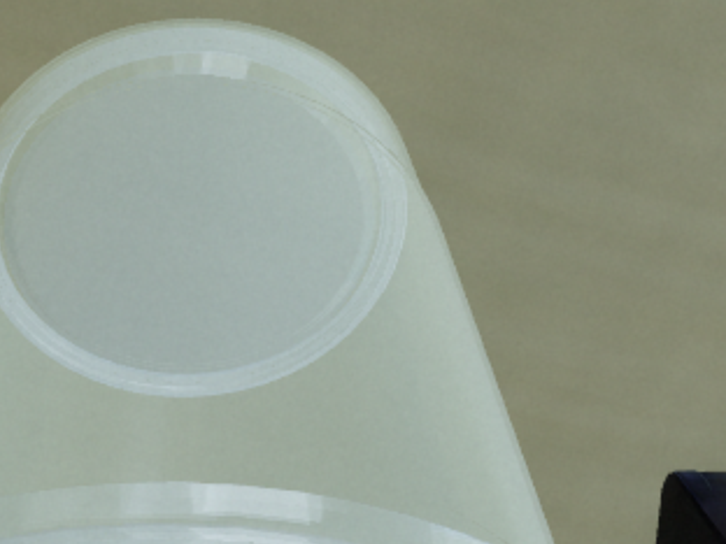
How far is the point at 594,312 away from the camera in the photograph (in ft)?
0.79

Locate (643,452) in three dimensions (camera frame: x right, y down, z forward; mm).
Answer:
(46, 30, 257)

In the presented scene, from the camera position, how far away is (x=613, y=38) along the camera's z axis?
21.3cm

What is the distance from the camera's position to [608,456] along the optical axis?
25.7cm

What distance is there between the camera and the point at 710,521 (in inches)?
4.54

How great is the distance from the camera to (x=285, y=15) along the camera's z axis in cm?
20.7

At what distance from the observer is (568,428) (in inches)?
9.95

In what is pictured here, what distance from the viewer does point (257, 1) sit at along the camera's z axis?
0.20m

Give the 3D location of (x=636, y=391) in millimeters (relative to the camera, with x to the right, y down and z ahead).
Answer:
(44, 20, 249)

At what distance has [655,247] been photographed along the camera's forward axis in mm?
234

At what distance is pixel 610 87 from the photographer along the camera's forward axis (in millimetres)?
218

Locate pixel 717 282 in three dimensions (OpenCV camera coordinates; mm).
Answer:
(54, 2, 238)
